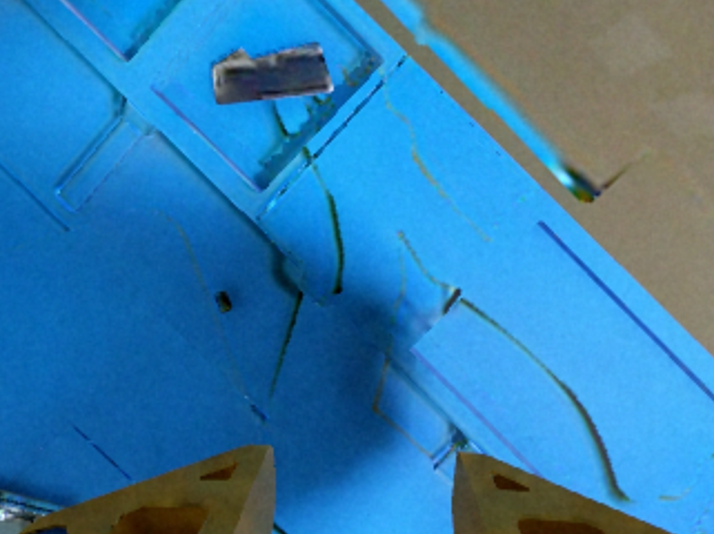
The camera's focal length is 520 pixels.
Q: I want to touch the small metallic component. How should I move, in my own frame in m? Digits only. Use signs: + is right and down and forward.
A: (-0.014, -0.061, 0.052)
